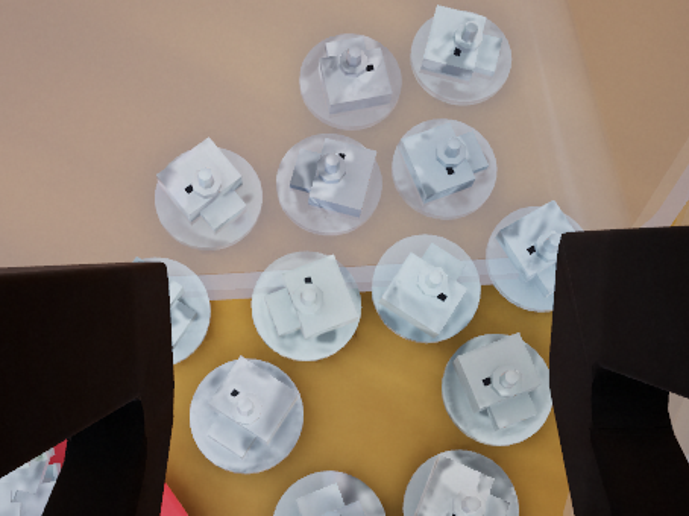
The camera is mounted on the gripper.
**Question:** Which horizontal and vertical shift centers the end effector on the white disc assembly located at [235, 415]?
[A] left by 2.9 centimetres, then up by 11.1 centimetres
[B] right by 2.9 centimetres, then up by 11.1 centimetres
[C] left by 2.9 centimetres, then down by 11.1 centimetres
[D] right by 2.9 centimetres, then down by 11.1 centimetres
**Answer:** C

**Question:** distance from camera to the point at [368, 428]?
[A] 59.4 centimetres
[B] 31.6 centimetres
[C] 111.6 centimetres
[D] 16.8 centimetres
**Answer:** B

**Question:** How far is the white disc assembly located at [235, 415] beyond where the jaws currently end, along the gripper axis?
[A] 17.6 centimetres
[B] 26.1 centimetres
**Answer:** A

